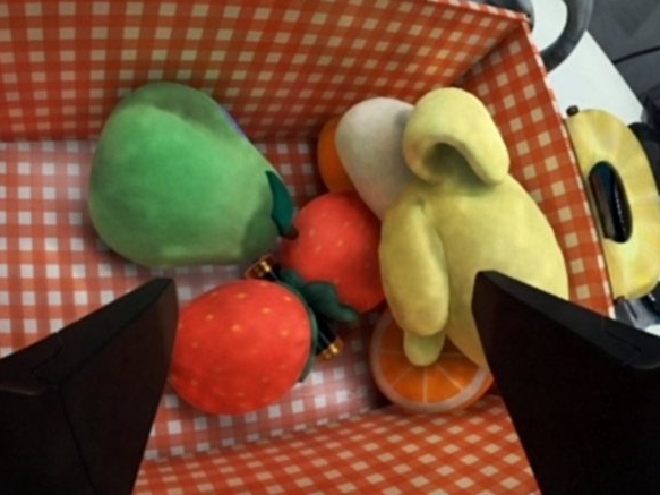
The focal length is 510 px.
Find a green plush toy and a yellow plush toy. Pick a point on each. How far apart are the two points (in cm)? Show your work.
Green plush toy: at (156, 168), depth ≈ 15.7 cm
Yellow plush toy: at (437, 158), depth ≈ 16.2 cm
Difference in the image plane ≈ 9.0 cm
Depth difference = 16.2 - 15.7 = 0.5 cm
Straight-line distance = √(difference in the image plane² + depth difference²) = √(9.0² + 0.5²) = 9.0 cm
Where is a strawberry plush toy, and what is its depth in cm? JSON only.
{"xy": [238, 321], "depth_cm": 15.9}
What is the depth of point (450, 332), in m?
0.17
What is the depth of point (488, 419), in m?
0.18
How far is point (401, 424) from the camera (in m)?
0.19
